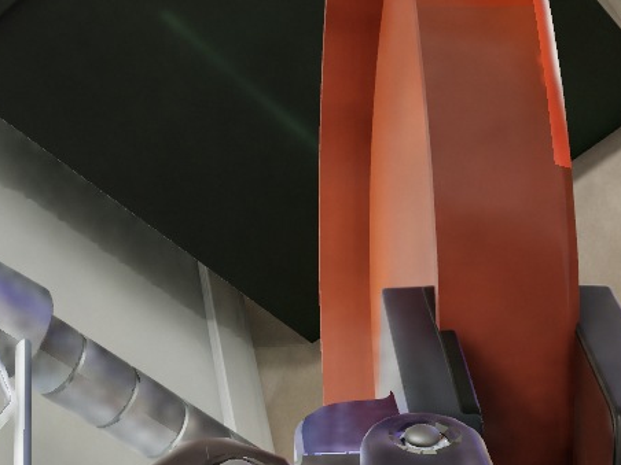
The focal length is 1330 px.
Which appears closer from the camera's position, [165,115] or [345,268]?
[345,268]

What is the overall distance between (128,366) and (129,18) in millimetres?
1031

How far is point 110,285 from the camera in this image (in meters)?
1.712

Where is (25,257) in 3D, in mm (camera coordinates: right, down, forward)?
(-341, 30, 1585)

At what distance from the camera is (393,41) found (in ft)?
0.836

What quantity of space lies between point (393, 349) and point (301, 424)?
0.017 meters

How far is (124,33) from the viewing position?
145.9cm

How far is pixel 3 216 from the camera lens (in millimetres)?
1601

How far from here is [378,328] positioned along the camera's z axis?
0.284 m

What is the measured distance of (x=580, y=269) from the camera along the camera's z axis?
159.4cm

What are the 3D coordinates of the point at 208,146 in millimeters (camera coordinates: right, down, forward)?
(-122, -103, 1581)

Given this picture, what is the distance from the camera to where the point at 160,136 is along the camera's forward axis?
156.0 centimetres

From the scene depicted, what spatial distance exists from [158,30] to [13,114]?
0.196 meters

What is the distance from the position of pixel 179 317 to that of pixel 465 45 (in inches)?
65.98

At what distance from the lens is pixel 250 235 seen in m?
1.686

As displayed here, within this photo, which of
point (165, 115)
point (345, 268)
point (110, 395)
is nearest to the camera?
point (345, 268)

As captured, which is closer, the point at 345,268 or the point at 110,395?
the point at 345,268
